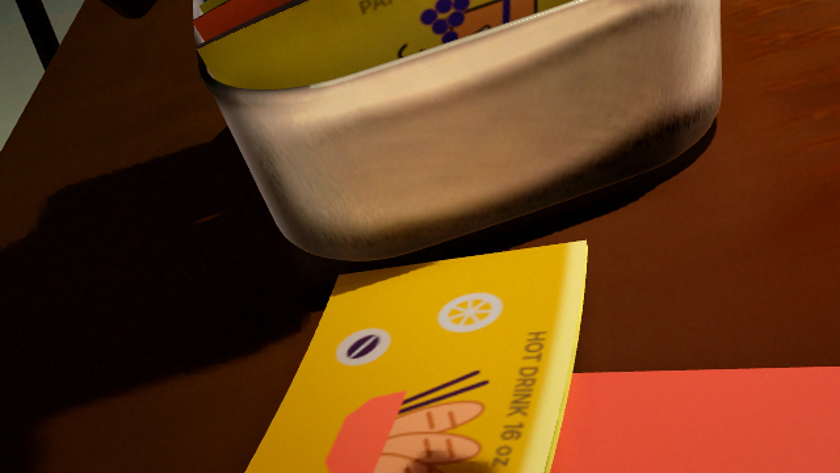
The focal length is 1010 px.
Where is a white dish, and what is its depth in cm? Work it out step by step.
Position in the image: (420, 145)
Opposite edges: (244, 159), (721, 99)
Span in the image = √((721 - 244)² + (159 - 99)²) = 481 px
True span ≈ 11.3 cm
Depth = focal length · true span / span in the image = 1010 · 11.3 / 481 = 23.7 cm
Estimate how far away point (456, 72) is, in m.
0.213
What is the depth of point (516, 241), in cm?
23.7
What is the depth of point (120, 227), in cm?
29.1
